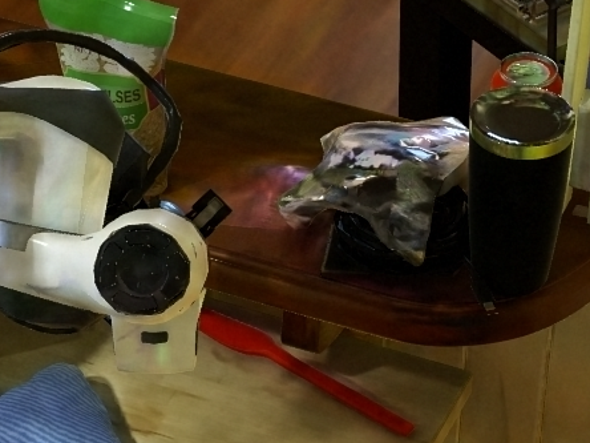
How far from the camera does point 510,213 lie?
2213 mm

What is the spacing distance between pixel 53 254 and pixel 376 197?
1.451 feet

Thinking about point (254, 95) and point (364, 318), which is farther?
point (254, 95)

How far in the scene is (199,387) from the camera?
2.414 m

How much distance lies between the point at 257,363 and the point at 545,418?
0.968ft

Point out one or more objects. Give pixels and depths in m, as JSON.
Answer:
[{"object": "long red utensil", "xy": [246, 338], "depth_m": 2.457}, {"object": "black tumbler", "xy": [505, 248], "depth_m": 2.240}, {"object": "crumpled bag", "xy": [386, 180], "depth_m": 2.289}]

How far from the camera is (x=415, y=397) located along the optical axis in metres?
2.409

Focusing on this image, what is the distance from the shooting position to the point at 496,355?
2501 millimetres

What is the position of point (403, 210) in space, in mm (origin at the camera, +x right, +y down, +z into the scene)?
(95, -9, 2274)

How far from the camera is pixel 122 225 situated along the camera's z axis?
74.70 inches

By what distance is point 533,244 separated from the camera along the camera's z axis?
88.13 inches

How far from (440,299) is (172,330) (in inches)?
12.88

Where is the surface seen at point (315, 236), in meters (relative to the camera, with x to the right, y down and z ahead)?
(0.019, 0.013, 2.348)

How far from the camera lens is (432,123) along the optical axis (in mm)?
2391

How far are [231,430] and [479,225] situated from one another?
312 millimetres

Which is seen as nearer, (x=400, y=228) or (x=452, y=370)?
(x=400, y=228)

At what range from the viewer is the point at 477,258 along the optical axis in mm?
2270
